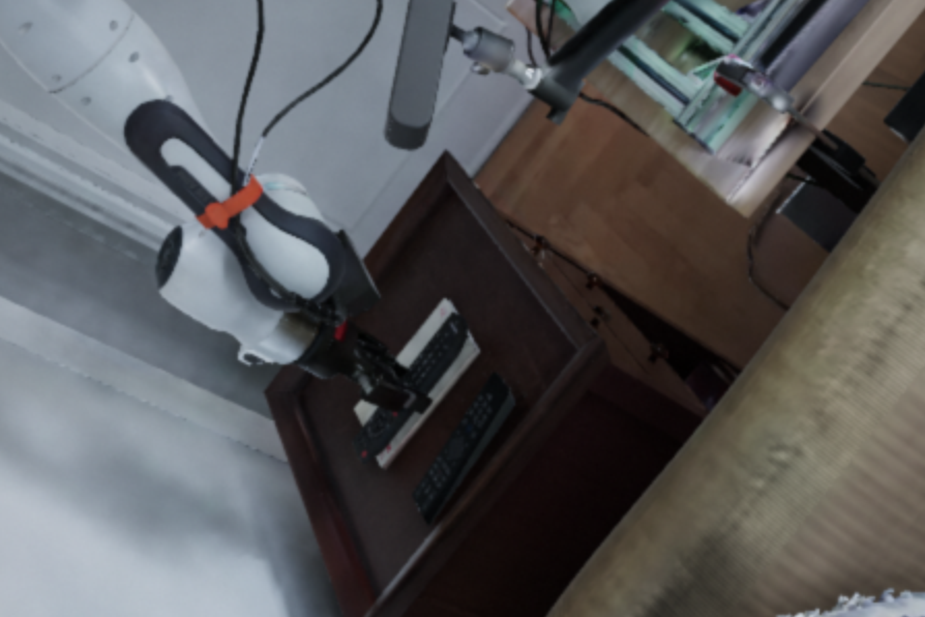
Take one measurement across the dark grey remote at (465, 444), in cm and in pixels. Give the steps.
Physical size ≈ 17.5 cm
Opposite edges: (420, 513), (506, 383)
Size in pixels = √((506 − 420)² + (513 − 383)²) = 156 px
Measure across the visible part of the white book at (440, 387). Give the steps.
Physical size ≈ 18.9 cm
Opposite edges: (382, 467), (474, 341)
Size in pixels = √((474 − 382)² + (467 − 341)²) = 156 px
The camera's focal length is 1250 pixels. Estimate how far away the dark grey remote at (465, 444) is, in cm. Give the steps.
Depth = focal length × physical size ÷ size in pixels = 1250 × 17.5 ÷ 156 = 140.2 cm
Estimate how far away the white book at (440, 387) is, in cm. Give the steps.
Depth = focal length × physical size ÷ size in pixels = 1250 × 18.9 ÷ 156 = 151.4 cm
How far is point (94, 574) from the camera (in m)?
1.33
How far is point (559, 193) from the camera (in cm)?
267.0
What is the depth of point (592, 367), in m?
1.29
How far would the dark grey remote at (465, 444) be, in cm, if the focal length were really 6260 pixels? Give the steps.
Depth = focal length × physical size ÷ size in pixels = 6260 × 17.5 ÷ 156 = 702.2 cm
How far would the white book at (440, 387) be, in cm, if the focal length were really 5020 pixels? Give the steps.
Depth = focal length × physical size ÷ size in pixels = 5020 × 18.9 ÷ 156 = 608.2 cm
